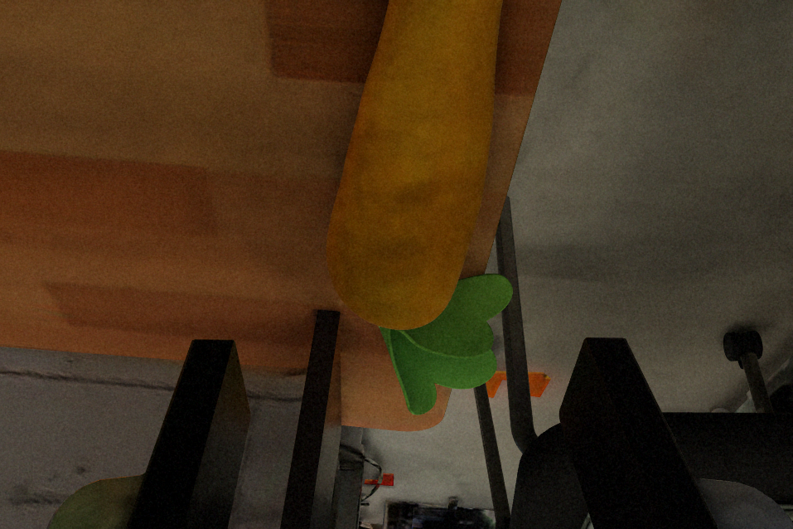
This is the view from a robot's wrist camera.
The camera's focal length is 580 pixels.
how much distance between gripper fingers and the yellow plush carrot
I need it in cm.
4.6 cm from the fingertips.
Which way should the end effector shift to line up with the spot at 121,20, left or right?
My answer: left.
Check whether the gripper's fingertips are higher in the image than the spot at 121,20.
No.
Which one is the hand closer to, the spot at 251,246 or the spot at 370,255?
Nearer: the spot at 370,255
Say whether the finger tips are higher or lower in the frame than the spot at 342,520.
The finger tips are higher in the frame.
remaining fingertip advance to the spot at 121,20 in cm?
Around 7.1 cm to go.
